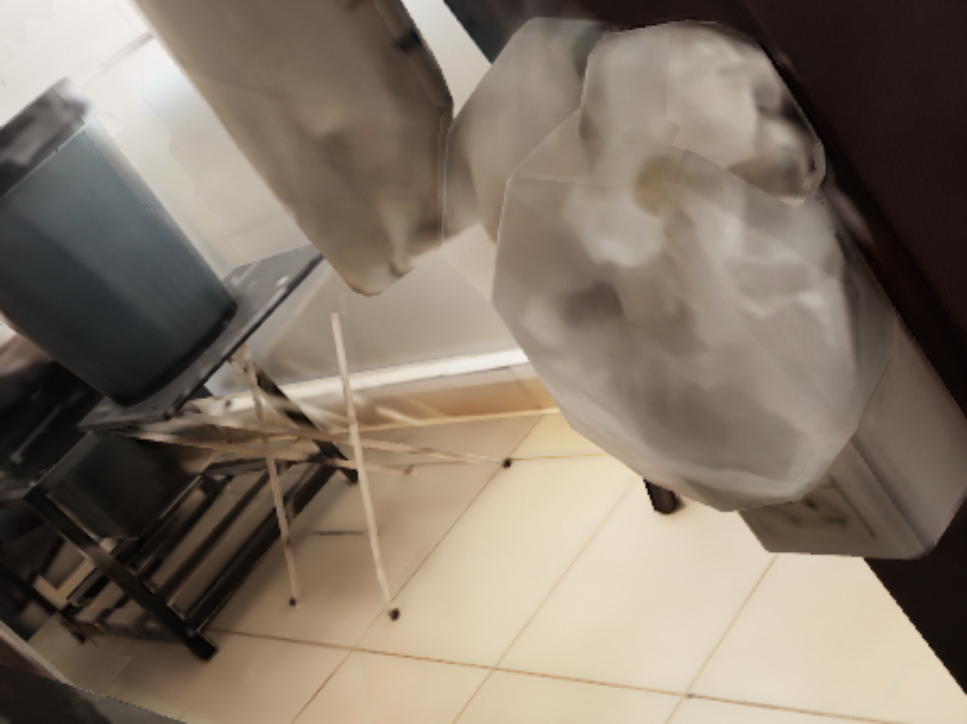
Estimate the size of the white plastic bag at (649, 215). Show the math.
Actual size ≈ 14.2 cm
Endpoints: (514, 33), (832, 462)
Size in pixels = √((832 − 514)² + (462 − 33)²) = 534 px
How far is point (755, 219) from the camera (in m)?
0.345
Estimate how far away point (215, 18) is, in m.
0.398
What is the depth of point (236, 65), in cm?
41.0
